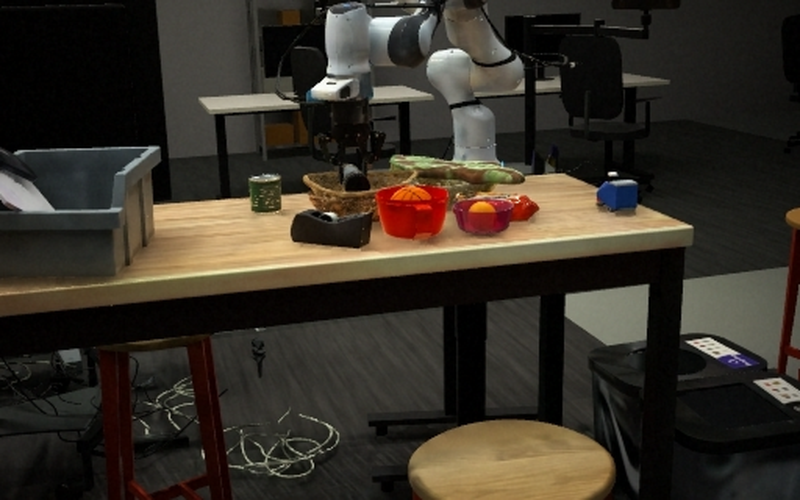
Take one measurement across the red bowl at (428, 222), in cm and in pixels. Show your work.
True span ≈ 12.7 cm
Edges: (378, 213), (445, 213)
Apparent span = 445 − 378 = 67 px
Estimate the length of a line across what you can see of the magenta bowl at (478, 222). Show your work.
True span ≈ 10.4 cm
Edges: (456, 216), (510, 216)
Apparent span = 510 − 456 = 54 px
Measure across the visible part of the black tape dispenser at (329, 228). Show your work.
True span ≈ 15.6 cm
Edges: (290, 227), (371, 230)
Apparent span = √((371 − 290)² + (230 − 227)²) = 81 px
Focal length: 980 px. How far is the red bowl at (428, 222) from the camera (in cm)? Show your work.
Distance from the camera = focal length × true span / apparent span = 980 × 12.7 / 67 = 185.8 cm
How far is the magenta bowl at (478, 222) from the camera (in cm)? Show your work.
Distance from the camera = focal length × true span / apparent span = 980 × 10.4 / 54 = 188.7 cm
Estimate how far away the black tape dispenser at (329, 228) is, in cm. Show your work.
Distance from the camera = focal length × true span / apparent span = 980 × 15.6 / 81 = 188.7 cm
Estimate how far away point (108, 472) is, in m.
2.372
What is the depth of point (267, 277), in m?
1.688
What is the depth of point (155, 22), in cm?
292.1
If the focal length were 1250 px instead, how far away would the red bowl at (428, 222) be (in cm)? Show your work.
Distance from the camera = focal length × true span / apparent span = 1250 × 12.7 / 67 = 236.9 cm
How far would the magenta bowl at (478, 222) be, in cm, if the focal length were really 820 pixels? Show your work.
Distance from the camera = focal length × true span / apparent span = 820 × 10.4 / 54 = 157.9 cm
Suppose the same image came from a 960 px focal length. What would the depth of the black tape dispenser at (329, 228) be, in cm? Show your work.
Distance from the camera = focal length × true span / apparent span = 960 × 15.6 / 81 = 184.9 cm
